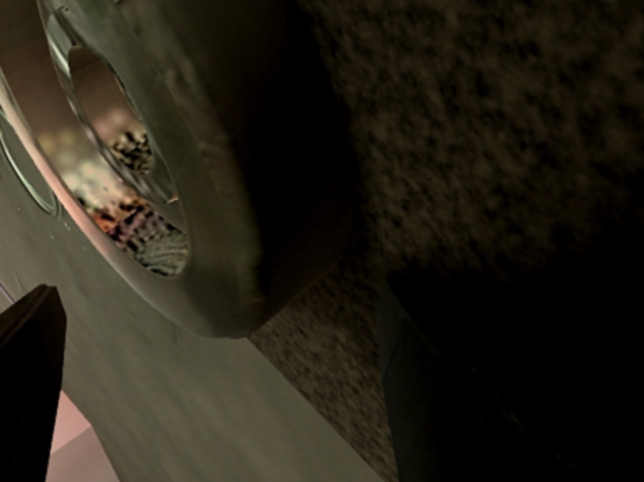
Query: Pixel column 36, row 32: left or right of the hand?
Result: left
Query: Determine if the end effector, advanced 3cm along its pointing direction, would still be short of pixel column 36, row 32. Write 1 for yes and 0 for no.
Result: 1
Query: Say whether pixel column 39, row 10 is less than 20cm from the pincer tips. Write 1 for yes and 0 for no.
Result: 1
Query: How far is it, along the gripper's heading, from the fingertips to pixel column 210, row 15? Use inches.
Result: 0.6in
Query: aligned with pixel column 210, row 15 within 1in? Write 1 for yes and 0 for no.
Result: 0
